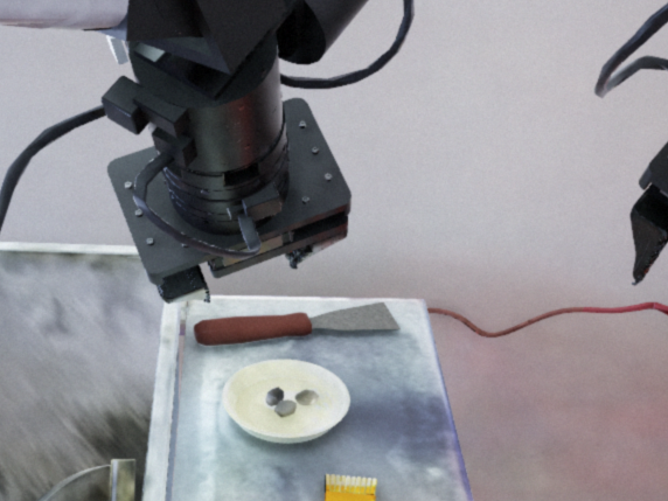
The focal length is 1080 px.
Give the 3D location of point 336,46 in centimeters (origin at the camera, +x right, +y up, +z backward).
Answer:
(0.2, 15.4, -81.3)

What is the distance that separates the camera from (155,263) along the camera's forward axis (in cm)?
49.1

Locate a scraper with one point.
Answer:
(252, 331)

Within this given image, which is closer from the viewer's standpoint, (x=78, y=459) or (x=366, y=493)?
(x=366, y=493)

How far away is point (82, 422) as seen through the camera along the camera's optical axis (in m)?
0.843

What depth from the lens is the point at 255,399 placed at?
72.5 cm

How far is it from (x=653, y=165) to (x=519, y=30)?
304mm

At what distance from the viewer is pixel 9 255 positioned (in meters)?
0.759

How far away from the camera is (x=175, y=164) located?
449mm

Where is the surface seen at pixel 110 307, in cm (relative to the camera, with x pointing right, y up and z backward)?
(-16.3, -4.2, -78.9)

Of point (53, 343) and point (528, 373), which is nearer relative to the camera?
point (53, 343)

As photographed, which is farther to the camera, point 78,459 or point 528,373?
point 528,373

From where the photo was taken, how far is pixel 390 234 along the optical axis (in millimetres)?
891

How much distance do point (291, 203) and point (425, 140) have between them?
36.7cm

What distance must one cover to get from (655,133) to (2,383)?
54.7cm

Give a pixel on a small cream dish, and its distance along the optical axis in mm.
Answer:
(331, 391), 730 mm

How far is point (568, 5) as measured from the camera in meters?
0.809

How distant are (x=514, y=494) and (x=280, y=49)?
69.0 cm

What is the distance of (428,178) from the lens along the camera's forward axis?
2.853 ft
